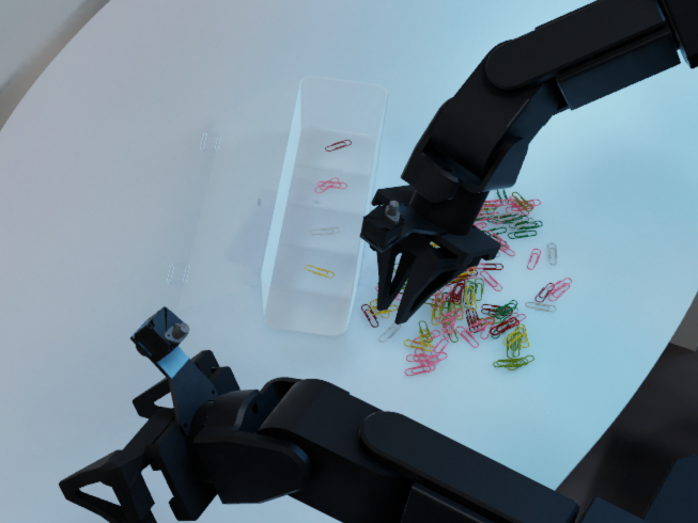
point x=372, y=500 distance from viewpoint:
1.27 meters
the clear plastic organizer at x=252, y=152 depth:
1.80 meters
depth order point x=638, y=26 vs point x=694, y=519 - farther:
Point x=694, y=519
camera range to point x=459, y=308:
1.72 meters
point x=230, y=498 range from camera:
1.32 meters
point x=455, y=460 observed depth:
1.26 meters
camera range to point x=202, y=465:
1.33 meters
